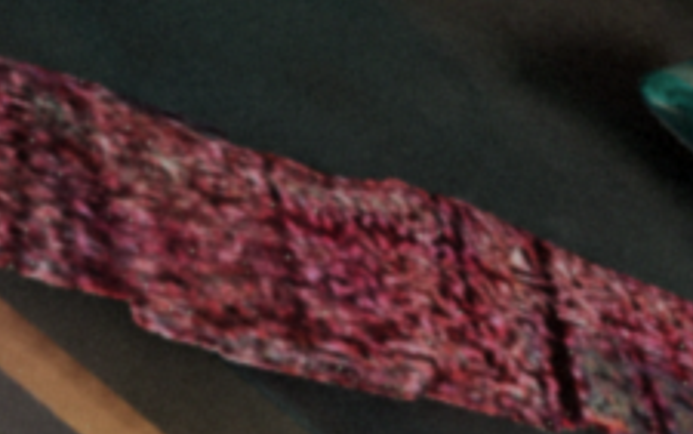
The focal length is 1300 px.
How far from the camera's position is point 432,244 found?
0.383m

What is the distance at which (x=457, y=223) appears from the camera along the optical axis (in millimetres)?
401

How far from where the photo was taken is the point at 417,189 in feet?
1.331

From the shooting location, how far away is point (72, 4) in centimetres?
39.9

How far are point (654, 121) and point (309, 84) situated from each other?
0.670ft

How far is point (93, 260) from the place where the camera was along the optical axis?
0.983 feet

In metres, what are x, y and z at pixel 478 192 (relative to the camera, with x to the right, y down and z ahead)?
(0.044, -0.008, 0.435)

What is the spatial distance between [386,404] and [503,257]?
0.319 ft

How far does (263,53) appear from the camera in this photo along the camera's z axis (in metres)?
0.437

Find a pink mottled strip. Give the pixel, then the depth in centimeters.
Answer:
(574, 358), 37.1 centimeters

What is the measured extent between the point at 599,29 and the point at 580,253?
234mm

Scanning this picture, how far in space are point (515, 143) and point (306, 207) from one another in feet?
0.464

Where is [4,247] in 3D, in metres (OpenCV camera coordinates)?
(-0.075, 0.007, 0.288)

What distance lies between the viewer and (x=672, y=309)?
0.429 m

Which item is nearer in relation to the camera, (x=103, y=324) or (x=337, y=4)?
(x=103, y=324)

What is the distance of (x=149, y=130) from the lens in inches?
14.02
